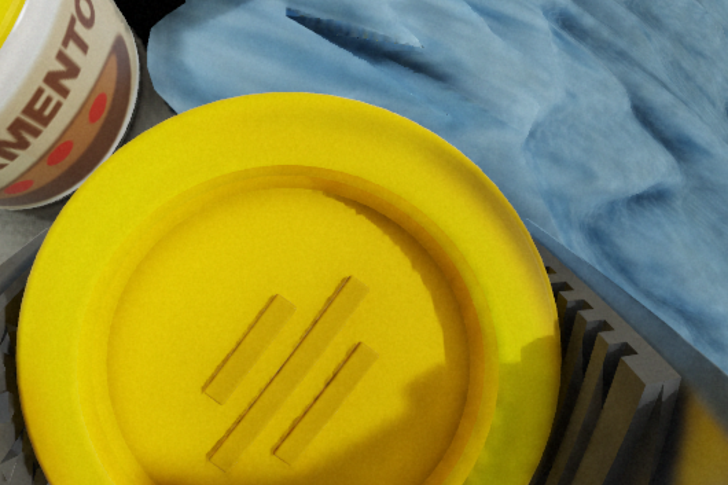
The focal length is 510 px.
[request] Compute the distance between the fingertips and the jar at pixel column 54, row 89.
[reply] 49 millimeters
